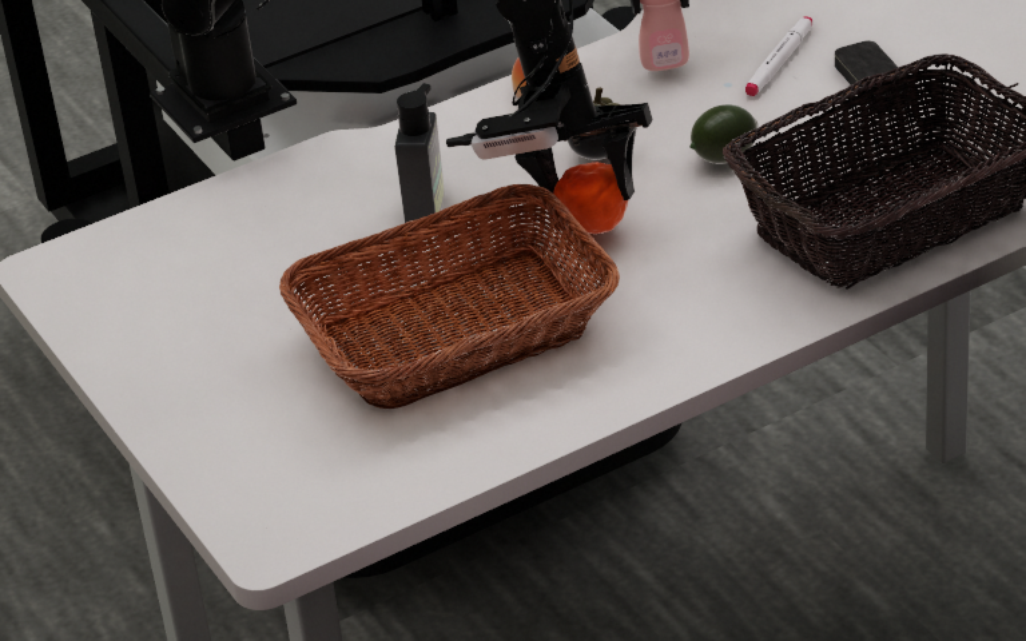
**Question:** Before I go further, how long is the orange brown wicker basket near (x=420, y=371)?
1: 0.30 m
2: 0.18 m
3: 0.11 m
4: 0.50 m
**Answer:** 1

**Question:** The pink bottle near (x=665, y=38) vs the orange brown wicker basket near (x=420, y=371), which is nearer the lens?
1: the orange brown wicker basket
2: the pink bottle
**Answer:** 1

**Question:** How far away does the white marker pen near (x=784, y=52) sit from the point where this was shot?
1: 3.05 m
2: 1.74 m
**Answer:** 1

